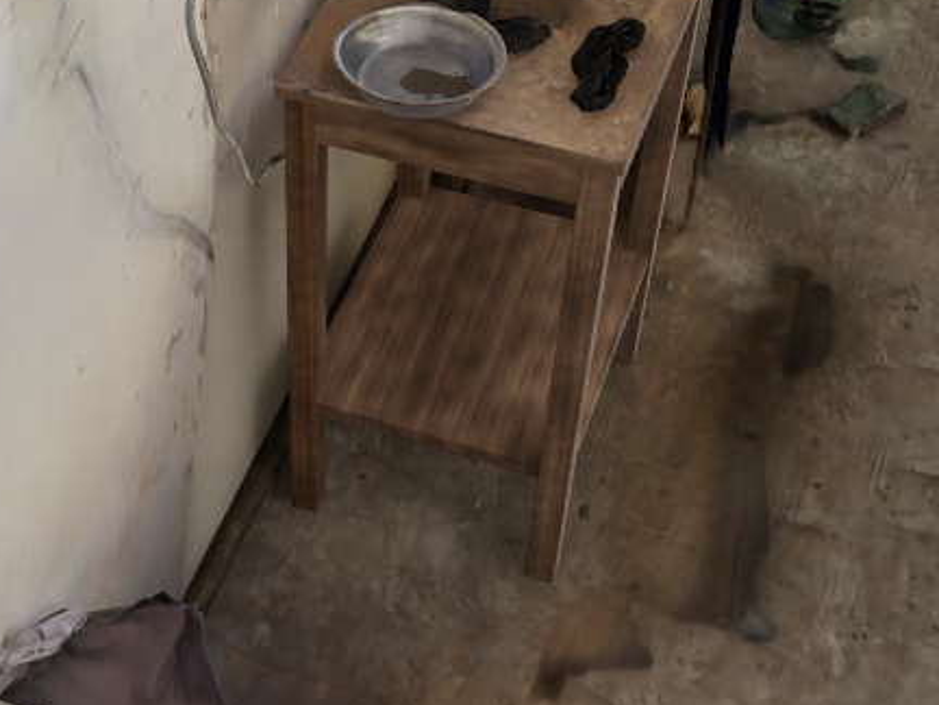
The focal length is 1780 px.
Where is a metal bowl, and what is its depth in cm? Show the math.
Location: (446, 59)
Opposite edges: (334, 60), (506, 60)
Span in pixels = 506 - 334 = 172 px
True span: about 18.7 cm
Depth = focal length * true span / span in pixels = 1780 * 18.7 / 172 = 193.5 cm
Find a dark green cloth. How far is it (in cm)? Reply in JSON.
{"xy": [790, 9], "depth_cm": 326.4}
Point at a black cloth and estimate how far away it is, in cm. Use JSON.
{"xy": [596, 59], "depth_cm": 196.2}
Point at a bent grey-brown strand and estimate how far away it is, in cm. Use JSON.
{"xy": [194, 48], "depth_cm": 170.2}
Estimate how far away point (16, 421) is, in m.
1.677
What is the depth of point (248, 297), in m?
2.299
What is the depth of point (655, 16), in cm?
204.4
